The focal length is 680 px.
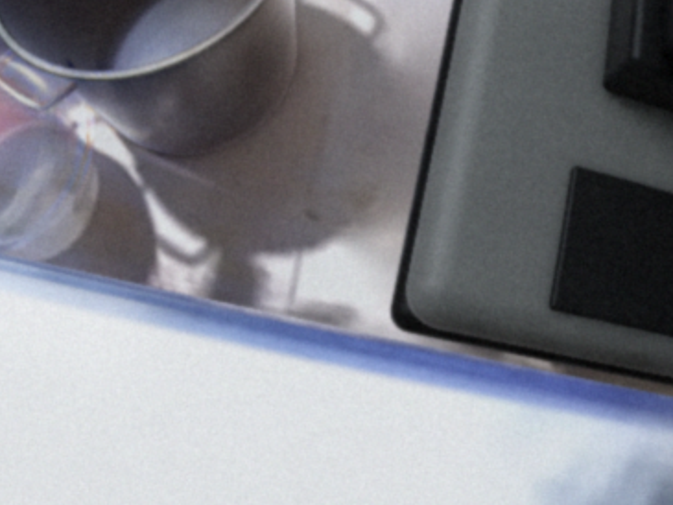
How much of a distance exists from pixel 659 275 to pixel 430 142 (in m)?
0.292

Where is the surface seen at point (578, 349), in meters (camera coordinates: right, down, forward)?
(0.244, 0.096, 0.647)

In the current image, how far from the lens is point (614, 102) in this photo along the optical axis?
0.665 m

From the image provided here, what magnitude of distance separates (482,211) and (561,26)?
9.05 inches

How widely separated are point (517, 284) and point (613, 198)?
0.136m

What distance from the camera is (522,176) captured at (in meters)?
0.654

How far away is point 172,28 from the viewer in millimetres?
881

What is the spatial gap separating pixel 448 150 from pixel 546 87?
125 mm

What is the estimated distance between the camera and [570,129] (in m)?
0.661

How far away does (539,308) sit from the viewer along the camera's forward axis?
2.087 feet

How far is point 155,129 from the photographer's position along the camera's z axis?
2.416 feet

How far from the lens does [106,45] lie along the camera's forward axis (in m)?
0.876

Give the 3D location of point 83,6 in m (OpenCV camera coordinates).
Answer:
(-0.325, -0.318, 0.792)

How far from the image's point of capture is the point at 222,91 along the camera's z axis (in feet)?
2.228

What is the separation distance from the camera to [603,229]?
639 mm

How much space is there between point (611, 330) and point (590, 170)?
164 mm

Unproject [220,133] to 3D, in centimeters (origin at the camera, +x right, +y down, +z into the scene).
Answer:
(-13.9, -14.3, 79.5)
